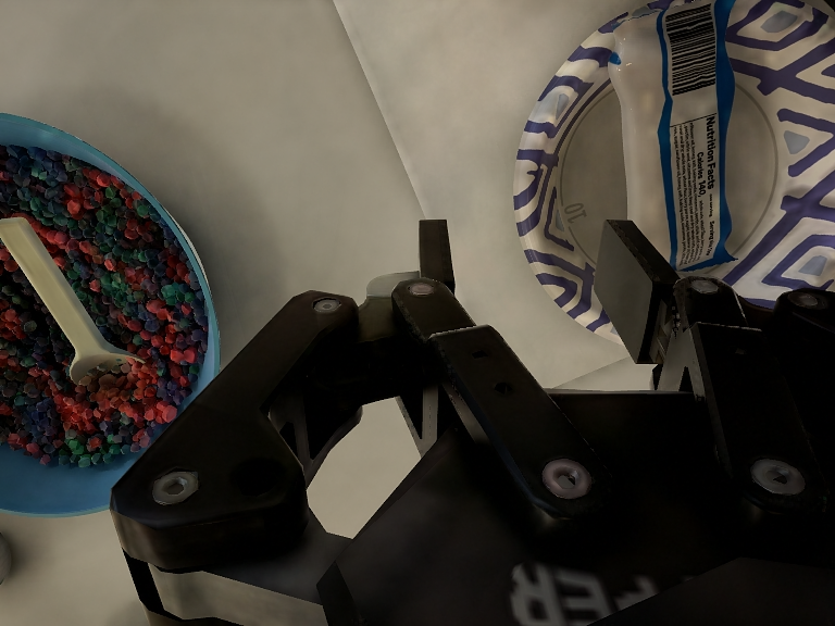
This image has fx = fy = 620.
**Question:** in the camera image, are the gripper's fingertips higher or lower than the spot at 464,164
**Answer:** The gripper's fingertips are lower in the camera image.

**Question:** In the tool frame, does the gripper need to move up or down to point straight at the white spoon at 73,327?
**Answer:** It's down in the gripper's frame.

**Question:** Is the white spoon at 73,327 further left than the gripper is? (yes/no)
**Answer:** yes

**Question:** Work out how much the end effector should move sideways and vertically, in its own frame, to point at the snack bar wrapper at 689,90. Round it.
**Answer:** You'd move 8 centimetres right and 2 centimetres up.

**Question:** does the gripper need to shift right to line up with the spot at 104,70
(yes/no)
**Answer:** no

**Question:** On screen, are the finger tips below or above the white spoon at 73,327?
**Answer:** In the picture, the finger tips are above the white spoon at 73,327.

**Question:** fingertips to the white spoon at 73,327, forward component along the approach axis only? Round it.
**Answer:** It's 6 centimetres.

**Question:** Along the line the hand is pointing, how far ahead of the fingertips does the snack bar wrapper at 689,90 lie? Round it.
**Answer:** 10 centimetres.

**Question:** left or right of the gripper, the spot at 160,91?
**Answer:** For the spot at 160,91, it's left.

